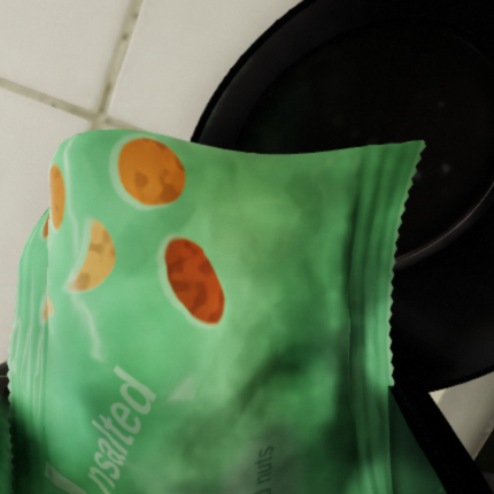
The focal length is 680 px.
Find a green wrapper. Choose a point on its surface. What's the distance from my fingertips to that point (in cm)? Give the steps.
Where the fingertips would meet: at (198, 403), depth: about 13.6 cm
Green wrapper: at (208, 303), depth: about 10.2 cm
Ahead = object depth - fingertip depth = 10.2 - 13.6 = -3.4 cm
Right of the fingertips: about 0.1 cm
Down from the fingertips: about -2.3 cm
Distance = sqrt(ahead^2 + right^2 + down^2) = sqrt((-3.4)^2 + 0.1^2 + (-2.3)^2) = 4.1 cm
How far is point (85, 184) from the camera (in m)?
0.096
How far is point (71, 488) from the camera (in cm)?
12.1
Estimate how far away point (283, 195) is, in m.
0.105
